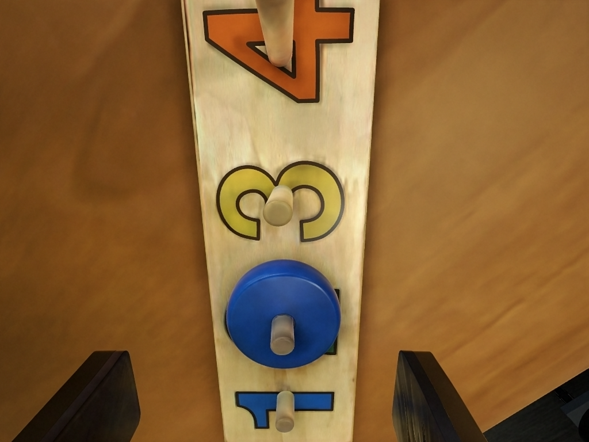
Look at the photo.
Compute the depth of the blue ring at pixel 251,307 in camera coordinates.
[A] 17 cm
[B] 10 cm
[B]
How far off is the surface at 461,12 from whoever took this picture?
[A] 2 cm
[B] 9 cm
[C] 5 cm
[B]
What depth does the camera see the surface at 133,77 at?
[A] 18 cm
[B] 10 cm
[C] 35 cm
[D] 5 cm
[B]
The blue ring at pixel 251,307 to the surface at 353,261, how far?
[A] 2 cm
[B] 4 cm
[B]
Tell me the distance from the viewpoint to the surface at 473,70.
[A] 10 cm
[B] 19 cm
[A]
